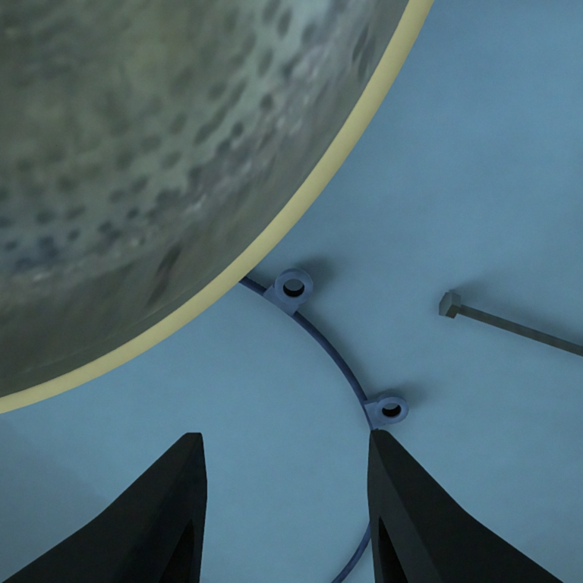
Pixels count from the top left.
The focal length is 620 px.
Question: sideways offset the metal bolt vs gripper
(a) right 7.8 cm
(b) left 7.8 cm
Answer: (a)

Question: I need to line up with the blue hoop @ column 374, row 412. How far sideways?
(a) right 4.6 cm
(b) left 4.6 cm
Answer: (a)

Question: how much sideways and how much vertical for the gripper to target point column 67, row 166
(a) right 8.4 cm; up 1.5 cm
(b) left 8.4 cm; up 1.5 cm
Answer: (b)

